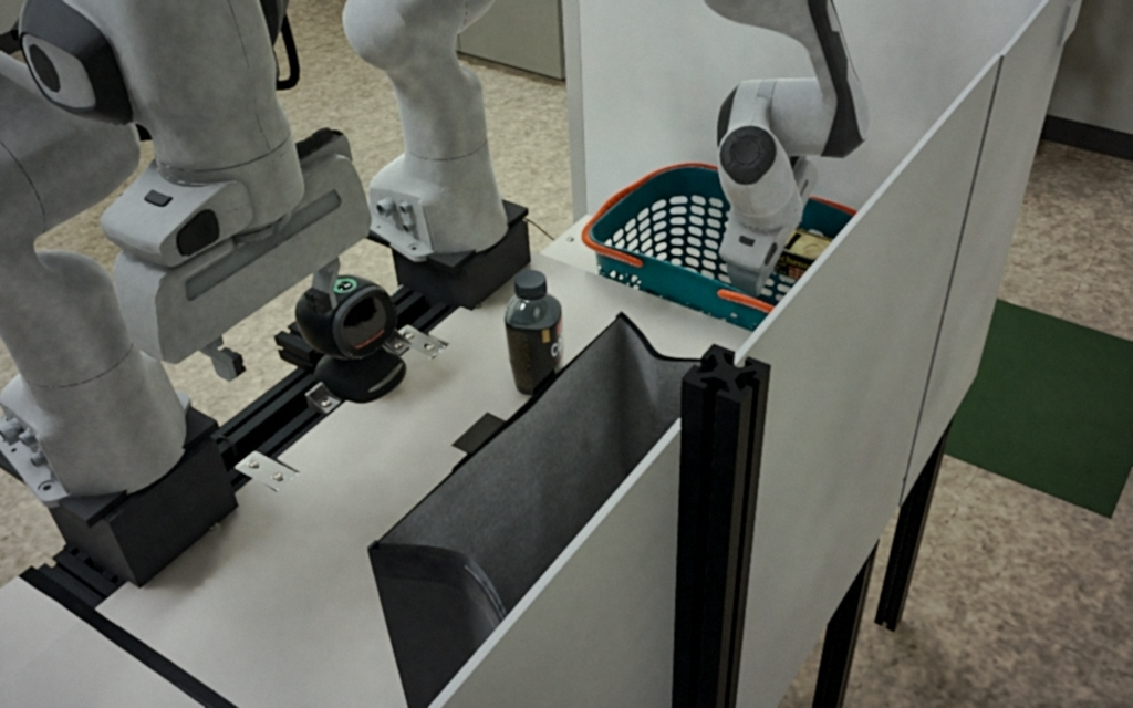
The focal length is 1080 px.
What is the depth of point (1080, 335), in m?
2.62
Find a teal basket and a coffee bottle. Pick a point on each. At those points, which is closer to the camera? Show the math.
Teal basket: pixel (718, 304), depth ≈ 144.6 cm
Coffee bottle: pixel (538, 318), depth ≈ 127.6 cm
Compare the depths: 127.6 < 144.6
Closer to the camera: coffee bottle
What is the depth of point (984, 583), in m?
2.08
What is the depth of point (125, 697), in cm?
105.5
